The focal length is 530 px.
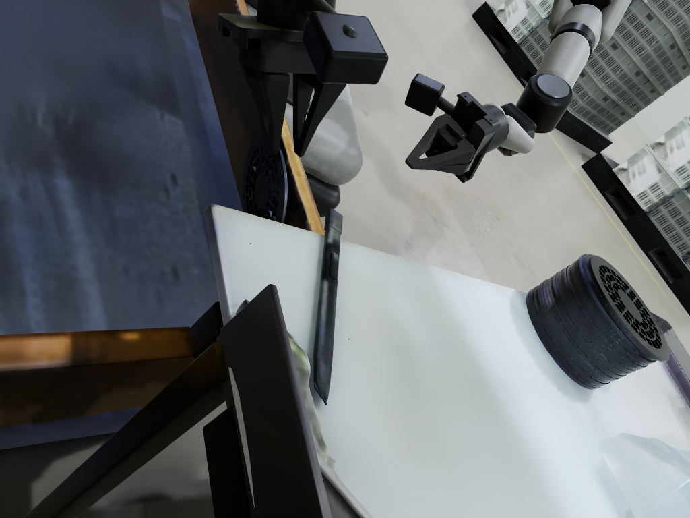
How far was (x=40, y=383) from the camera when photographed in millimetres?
252

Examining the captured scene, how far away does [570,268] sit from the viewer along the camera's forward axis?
44.6 cm

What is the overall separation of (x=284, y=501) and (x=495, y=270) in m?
1.428

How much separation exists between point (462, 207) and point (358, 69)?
1.373 m

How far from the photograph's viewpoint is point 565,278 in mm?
440

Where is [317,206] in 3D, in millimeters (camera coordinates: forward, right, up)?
(954, -49, 95)

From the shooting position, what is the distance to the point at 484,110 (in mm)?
629

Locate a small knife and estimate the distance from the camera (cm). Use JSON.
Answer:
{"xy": [323, 334], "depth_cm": 25.7}

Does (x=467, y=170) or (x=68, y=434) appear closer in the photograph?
(x=68, y=434)

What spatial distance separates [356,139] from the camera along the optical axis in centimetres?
93.2

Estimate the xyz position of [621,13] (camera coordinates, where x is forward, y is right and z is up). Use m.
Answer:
(0.829, 0.432, 0.384)

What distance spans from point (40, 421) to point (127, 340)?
0.076 metres

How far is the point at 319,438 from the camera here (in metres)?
0.214

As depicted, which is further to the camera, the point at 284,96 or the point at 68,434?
the point at 68,434

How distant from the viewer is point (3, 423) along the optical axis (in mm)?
276

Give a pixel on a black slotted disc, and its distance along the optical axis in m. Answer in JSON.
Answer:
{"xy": [265, 199], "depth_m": 0.462}

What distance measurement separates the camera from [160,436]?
0.844 ft

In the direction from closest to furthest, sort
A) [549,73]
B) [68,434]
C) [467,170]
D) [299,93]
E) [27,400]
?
1. [27,400]
2. [299,93]
3. [68,434]
4. [467,170]
5. [549,73]

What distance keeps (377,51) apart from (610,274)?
0.931 feet
